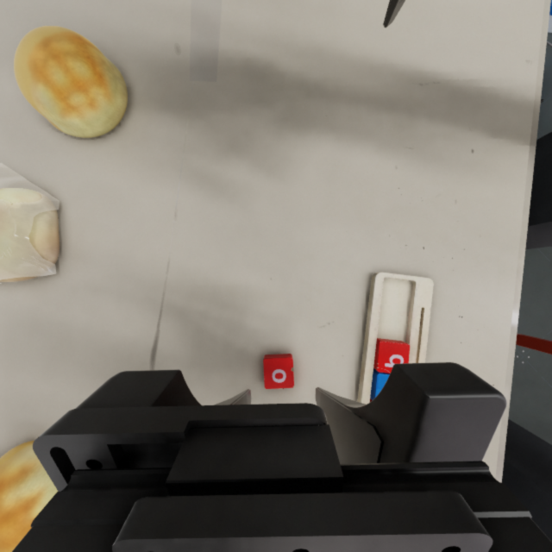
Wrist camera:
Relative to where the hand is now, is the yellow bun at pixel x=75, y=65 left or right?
From what I can see, left.
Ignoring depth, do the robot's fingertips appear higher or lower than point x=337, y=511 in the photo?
In the photo, the robot's fingertips appear higher than point x=337, y=511.
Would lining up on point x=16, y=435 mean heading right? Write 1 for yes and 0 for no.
0
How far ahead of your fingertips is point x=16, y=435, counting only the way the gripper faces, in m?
Approx. 0.023 meters.
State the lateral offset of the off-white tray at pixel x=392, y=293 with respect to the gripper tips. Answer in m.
Roughly 0.121 meters right for the off-white tray at pixel x=392, y=293.
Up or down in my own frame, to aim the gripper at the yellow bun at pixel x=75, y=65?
In the gripper frame, pointing straight at the yellow bun at pixel x=75, y=65 requires the gripper to move up.
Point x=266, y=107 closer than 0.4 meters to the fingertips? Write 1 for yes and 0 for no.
1
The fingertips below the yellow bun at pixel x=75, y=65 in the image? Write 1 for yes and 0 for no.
1.
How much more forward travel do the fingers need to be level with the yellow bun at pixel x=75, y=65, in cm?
The yellow bun at pixel x=75, y=65 is 9.7 centimeters ahead.
